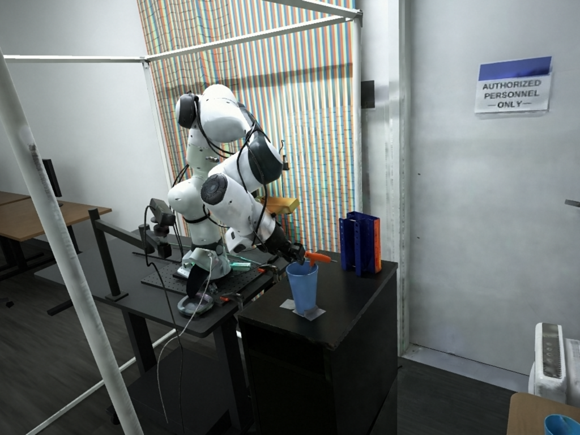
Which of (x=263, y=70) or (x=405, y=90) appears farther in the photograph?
(x=263, y=70)

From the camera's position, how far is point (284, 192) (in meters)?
2.238

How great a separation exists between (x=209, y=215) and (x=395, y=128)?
3.356 feet

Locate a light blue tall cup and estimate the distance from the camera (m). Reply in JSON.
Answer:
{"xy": [300, 280], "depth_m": 1.023}

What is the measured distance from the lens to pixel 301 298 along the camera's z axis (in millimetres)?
1049

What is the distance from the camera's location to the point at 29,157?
0.603 m

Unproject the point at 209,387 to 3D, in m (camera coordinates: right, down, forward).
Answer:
(-0.410, 0.865, 1.912)

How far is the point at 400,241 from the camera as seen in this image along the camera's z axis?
202.4 centimetres

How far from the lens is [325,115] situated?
1.931 m

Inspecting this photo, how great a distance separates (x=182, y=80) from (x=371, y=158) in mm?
1316

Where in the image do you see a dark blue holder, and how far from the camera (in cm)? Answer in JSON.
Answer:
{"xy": [353, 241], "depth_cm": 129.1}

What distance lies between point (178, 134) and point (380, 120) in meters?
1.407

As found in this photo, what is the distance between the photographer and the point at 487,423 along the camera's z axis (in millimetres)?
1780

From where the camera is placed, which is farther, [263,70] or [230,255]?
[263,70]

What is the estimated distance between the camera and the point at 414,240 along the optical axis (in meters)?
2.118

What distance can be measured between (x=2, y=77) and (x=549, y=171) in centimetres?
192.5

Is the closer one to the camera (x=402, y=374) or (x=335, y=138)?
(x=335, y=138)

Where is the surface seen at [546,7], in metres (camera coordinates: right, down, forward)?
(1.018, -0.836, 1.495)

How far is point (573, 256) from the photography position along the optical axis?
67.69 inches
